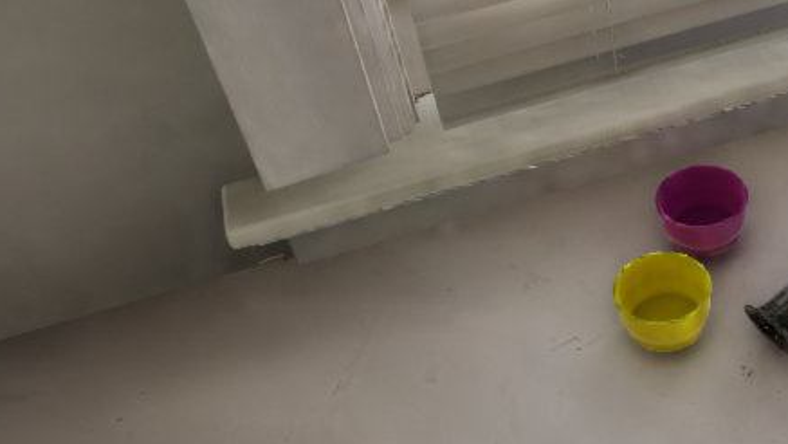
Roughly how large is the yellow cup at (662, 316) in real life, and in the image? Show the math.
Real span ≈ 6.1 cm
Edges: (662, 253), (662, 351)
Span in the image = 351 − 253 = 98 px
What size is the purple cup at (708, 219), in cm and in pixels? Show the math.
Real span ≈ 6.2 cm
Edges: (693, 166), (718, 254)
Span in the image = √((718 − 693)² + (254 − 166)²) = 91 px
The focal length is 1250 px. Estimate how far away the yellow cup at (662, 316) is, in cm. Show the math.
Distance from the camera = focal length × real span / span in the image = 1250 × 6.1 / 98 = 77.8 cm
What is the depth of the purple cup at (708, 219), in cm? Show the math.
Distance from the camera = focal length × real span / span in the image = 1250 × 6.2 / 91 = 85.2 cm
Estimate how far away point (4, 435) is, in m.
0.787
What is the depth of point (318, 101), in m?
0.769
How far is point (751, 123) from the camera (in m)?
0.875
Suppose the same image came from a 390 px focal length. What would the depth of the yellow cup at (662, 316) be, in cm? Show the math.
Distance from the camera = focal length × real span / span in the image = 390 × 6.1 / 98 = 24.3 cm
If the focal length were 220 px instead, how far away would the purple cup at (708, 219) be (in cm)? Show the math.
Distance from the camera = focal length × real span / span in the image = 220 × 6.2 / 91 = 15.0 cm
